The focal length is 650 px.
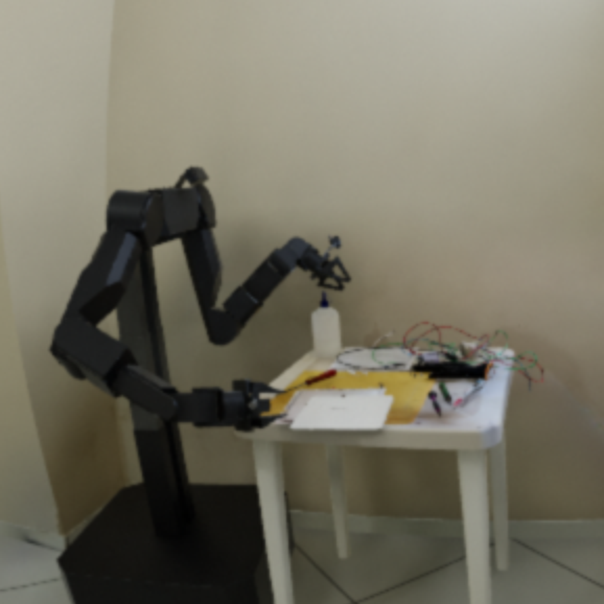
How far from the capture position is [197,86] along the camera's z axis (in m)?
2.082

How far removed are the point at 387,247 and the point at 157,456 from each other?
3.031 feet

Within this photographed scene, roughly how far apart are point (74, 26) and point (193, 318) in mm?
1123

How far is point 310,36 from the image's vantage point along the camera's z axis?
1914mm

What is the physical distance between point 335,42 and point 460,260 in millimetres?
777

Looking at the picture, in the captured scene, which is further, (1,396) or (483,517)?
(1,396)

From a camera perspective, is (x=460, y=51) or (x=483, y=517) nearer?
(x=483, y=517)

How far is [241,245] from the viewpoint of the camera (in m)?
2.135

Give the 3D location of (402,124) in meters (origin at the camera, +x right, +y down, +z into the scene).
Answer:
(0.294, -0.533, 1.870)

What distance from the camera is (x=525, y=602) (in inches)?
64.99

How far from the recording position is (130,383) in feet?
4.029

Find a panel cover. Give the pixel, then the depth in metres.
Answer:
(360, 414), 1.340 metres

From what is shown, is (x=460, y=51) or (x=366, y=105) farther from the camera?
(x=366, y=105)

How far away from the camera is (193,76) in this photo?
208.0cm

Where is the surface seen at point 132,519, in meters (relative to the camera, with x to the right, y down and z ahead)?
(-0.553, 0.690, 1.954)

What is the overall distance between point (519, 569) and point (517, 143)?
1310mm

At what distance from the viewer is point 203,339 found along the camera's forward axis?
88.96 inches

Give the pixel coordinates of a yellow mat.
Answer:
(404,402)

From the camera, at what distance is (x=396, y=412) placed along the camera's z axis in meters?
1.358
